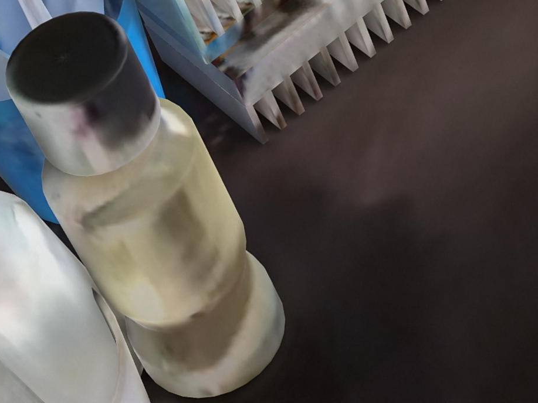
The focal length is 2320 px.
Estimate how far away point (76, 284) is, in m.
0.602
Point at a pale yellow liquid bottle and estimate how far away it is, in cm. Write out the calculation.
Pixel: (167, 229)
Edge pixels: (69, 240), (215, 167)
Size in the image = √((215 − 69)² + (240 − 167)²) = 163 px
Real size ≈ 4.1 cm
Depth = focal length × real size / size in the image = 2320 × 4.1 / 163 = 58.4 cm
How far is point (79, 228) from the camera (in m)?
0.570
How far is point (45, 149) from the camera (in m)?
0.558
